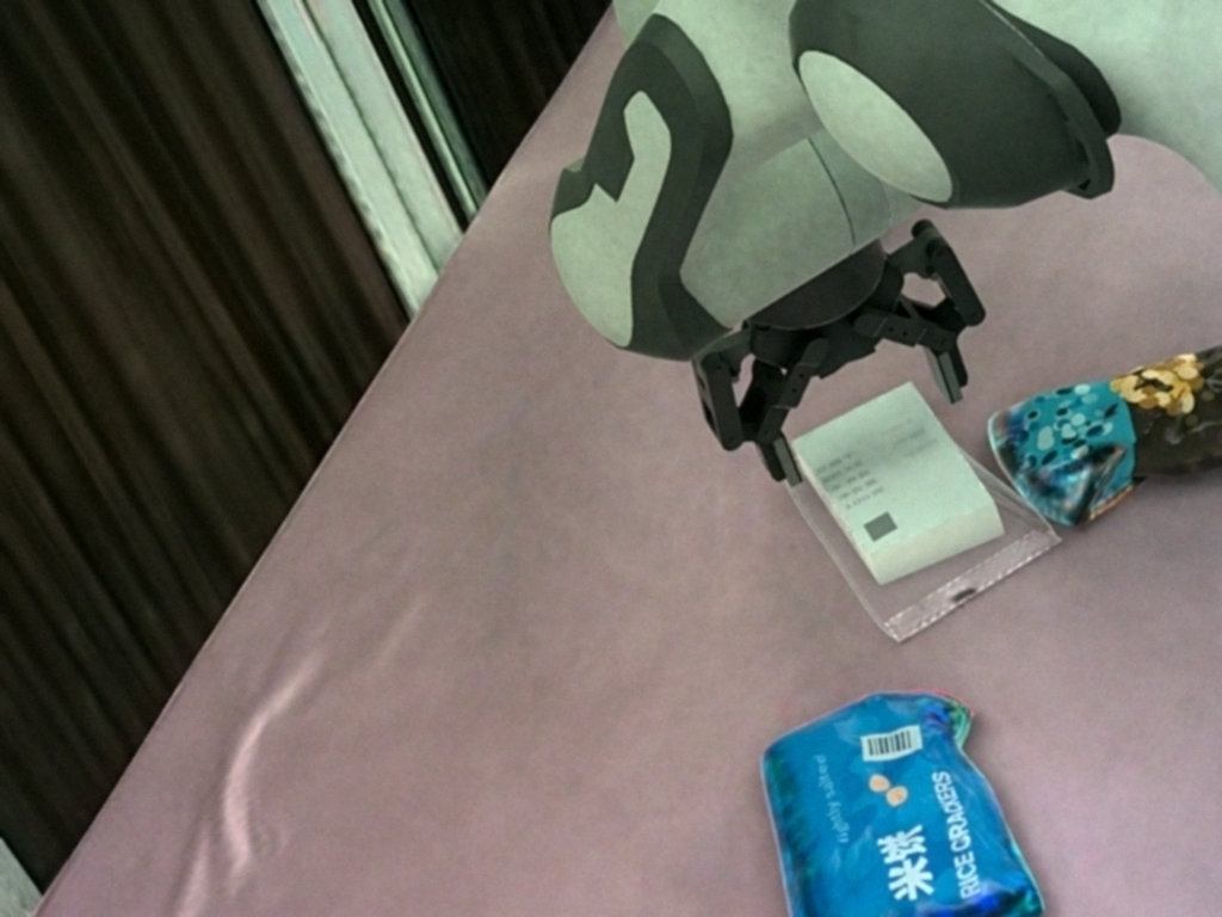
**Question:** Quick one: is the white packet at (931, 546) under 0.12 m wide?
**Answer:** yes

**Question:** If I'm looking through this camera, how far away is the white packet at (931, 546), in m? Tell me briefly.
**Answer:** Roughly 1.74 m from the viewpoint.

